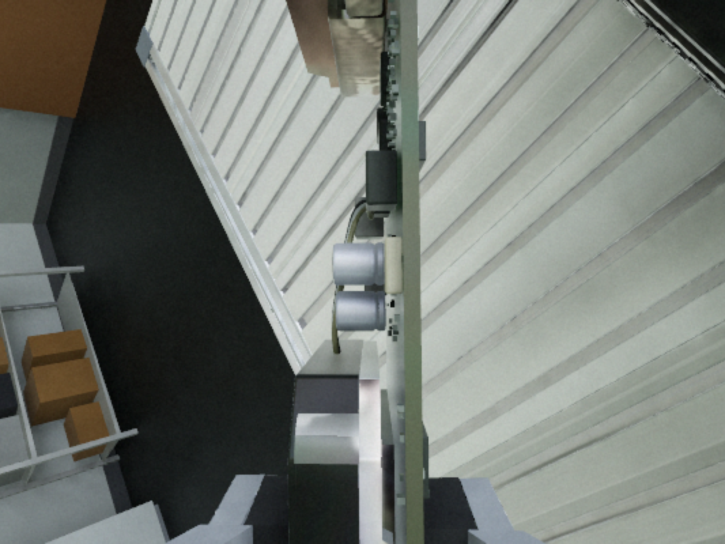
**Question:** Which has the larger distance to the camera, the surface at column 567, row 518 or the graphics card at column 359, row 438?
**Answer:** The surface at column 567, row 518, by depth.

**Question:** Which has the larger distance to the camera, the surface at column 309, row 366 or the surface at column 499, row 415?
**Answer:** The surface at column 499, row 415, by depth.

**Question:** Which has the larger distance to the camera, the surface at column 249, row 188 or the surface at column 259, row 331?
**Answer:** The surface at column 259, row 331, by depth.

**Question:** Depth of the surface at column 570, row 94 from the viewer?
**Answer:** Around 30.0 cm.

